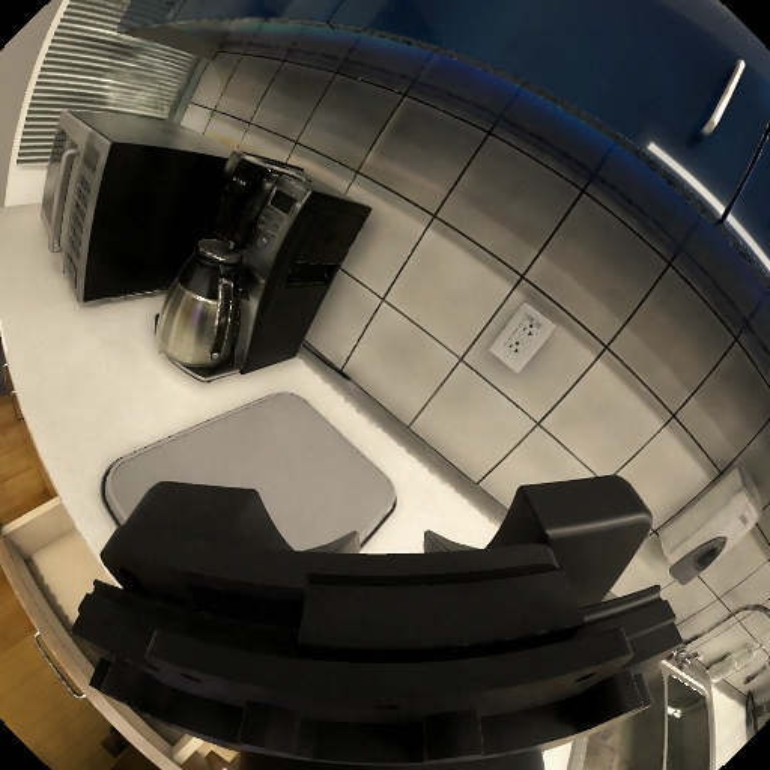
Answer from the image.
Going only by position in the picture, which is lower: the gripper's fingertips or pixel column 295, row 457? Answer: The gripper's fingertips are lower in the picture.
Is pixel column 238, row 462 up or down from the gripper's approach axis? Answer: Move down.
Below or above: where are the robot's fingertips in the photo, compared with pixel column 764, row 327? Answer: The robot's fingertips appear below pixel column 764, row 327 in the photo.
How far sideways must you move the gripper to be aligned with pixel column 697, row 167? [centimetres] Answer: Something like 24.4 centimetres right.
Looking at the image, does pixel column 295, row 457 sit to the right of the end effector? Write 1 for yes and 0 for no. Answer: 0
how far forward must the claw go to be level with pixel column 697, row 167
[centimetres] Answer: 11.8 centimetres more.
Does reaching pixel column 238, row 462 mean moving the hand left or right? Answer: That's left.
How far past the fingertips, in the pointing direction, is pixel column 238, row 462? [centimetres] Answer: Pixel column 238, row 462 is 26.2 centimetres ahead.
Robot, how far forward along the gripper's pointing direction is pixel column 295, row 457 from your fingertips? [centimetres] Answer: I'd say 31.9 centimetres.
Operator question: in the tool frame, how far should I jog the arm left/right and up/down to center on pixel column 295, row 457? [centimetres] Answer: You'd move 14.5 centimetres left and 20.3 centimetres down.
